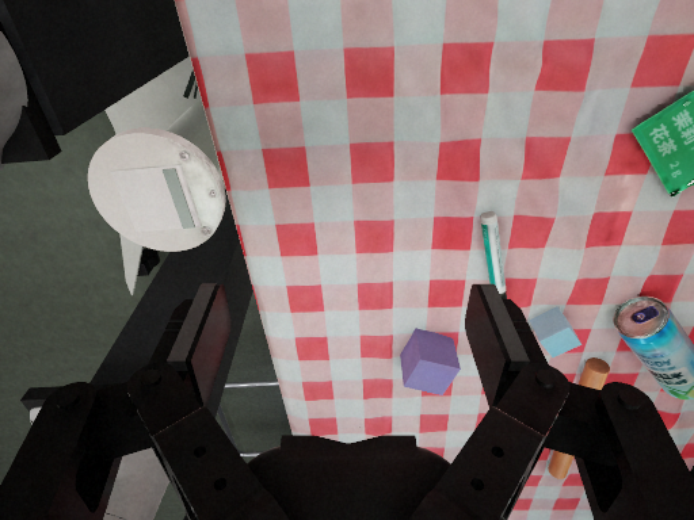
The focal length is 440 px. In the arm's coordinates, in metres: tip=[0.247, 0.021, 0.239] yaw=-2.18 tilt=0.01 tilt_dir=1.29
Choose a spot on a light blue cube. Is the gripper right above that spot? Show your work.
Light blue cube: at (560, 341)
Where the gripper would land: (351, 96)
Error right in the image ≈ 0.240 m
Error up in the image ≈ -0.258 m
Image right, in the arm's axes = (cos(yaw), sin(yaw)) = (cos(-2.18), sin(-2.18)) = (-0.572, -0.820)
Image up, in the arm's axes = (-sin(yaw), cos(yaw)) = (0.820, -0.572)
Move = error right · image right + error up · image up = 0.240 · (-0.572, -0.820) + (-0.258) · (0.820, -0.572) = (-0.349, -0.049) m
Goal = tip + move = (0.247, 0.021) + (-0.349, -0.049) = (-0.102, -0.028) m
Distance to move = √((-0.349)² + (-0.049)²) = 0.352 m
Lined up (within 0.02 m)? 0.352 ≥ 0.02, so no
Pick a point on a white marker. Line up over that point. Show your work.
White marker: at (495, 279)
Where the gripper would land: (351, 96)
Error right in the image ≈ 0.158 m
Error up in the image ≈ -0.186 m
Image right, in the arm's axes = (cos(yaw), sin(yaw)) = (cos(-2.18), sin(-2.18)) = (-0.572, -0.820)
Image up, in the arm's axes = (-sin(yaw), cos(yaw)) = (0.820, -0.572)
Move = error right · image right + error up · image up = 0.158 · (-0.572, -0.820) + (-0.186) · (0.820, -0.572) = (-0.243, -0.023) m
Goal = tip + move = (0.247, 0.021) + (-0.243, -0.023) = (0.004, -0.002) m
Distance to move = √((-0.243)² + (-0.023)²) = 0.244 m
Lined up before the move (within 0.02 m)? 0.244 ≥ 0.02, so no
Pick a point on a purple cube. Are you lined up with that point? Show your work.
Purple cube: at (423, 356)
Where the gripper would land: (351, 96)
Error right in the image ≈ 0.086 m
Error up in the image ≈ -0.275 m
Image right, in the arm's axes = (cos(yaw), sin(yaw)) = (cos(-2.18), sin(-2.18)) = (-0.572, -0.820)
Image up, in the arm's axes = (-sin(yaw), cos(yaw)) = (0.820, -0.572)
Move = error right · image right + error up · image up = 0.086 · (-0.572, -0.820) + (-0.275) · (0.820, -0.572) = (-0.275, 0.087) m
Goal = tip + move = (0.247, 0.021) + (-0.275, 0.087) = (-0.028, 0.108) m
Distance to move = √((-0.275)² + 0.087²) = 0.288 m
Lined up (within 0.02 m)? 0.288 ≥ 0.02, so no
